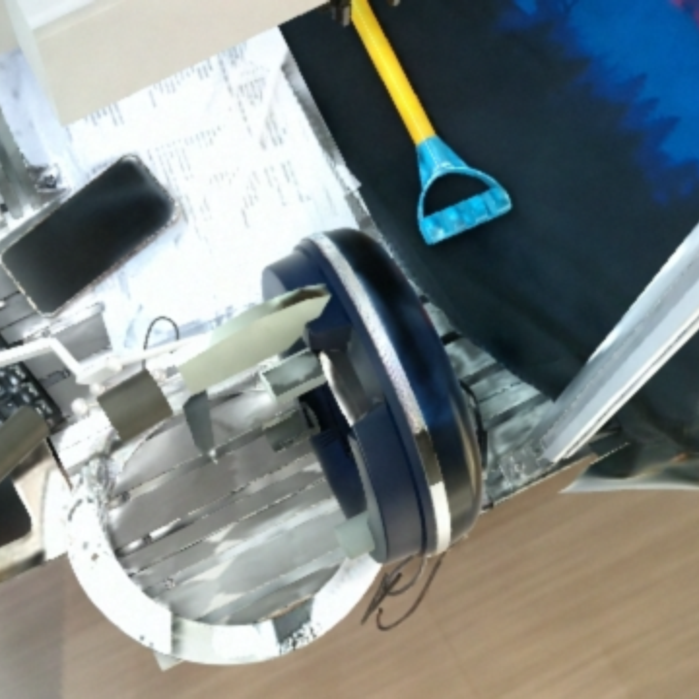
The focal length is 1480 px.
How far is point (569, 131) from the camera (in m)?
1.298
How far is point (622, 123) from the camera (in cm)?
129.7
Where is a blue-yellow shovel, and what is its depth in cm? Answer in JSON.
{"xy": [416, 121], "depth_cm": 128.5}
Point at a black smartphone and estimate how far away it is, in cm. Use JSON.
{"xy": [88, 243], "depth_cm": 127.6}
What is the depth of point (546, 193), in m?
1.284
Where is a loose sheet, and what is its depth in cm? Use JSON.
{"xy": [138, 325], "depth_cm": 126.5}
